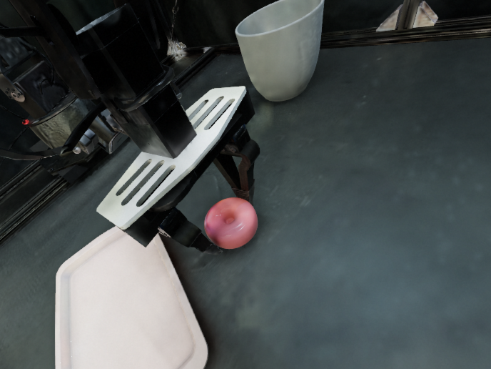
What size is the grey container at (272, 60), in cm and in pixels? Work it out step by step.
Physical span ~ 14.5 cm
Opposite edges: (275, 1), (302, 91)
Span in pixels = sqrt((302 - 275)**2 + (91 - 1)**2) = 94 px
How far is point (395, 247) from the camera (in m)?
0.201
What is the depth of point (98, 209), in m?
0.165
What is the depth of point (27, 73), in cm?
39.1
